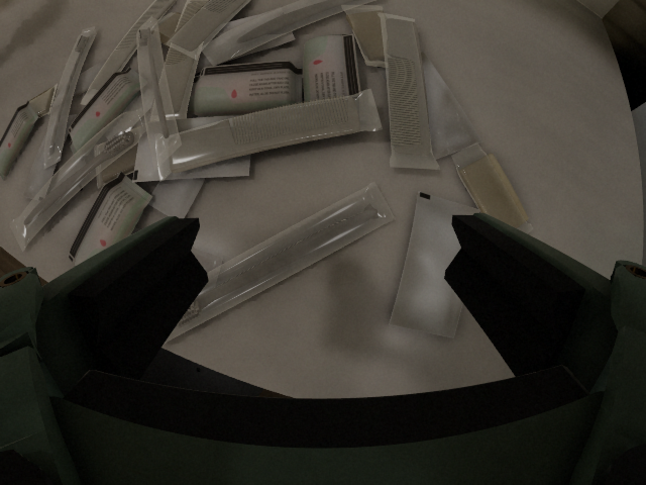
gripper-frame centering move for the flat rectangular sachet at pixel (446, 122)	right by 9.3 centimetres, then up by 4.9 centimetres
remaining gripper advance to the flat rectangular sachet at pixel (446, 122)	12.6 centimetres
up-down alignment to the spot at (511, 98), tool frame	up by 8.2 centimetres
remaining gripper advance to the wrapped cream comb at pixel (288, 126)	10.8 centimetres
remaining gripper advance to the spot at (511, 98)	14.7 centimetres
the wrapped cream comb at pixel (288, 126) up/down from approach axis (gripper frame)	up by 4.1 centimetres
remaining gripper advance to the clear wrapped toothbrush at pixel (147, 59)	13.6 centimetres
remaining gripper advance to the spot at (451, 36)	17.6 centimetres
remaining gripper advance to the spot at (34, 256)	8.3 centimetres
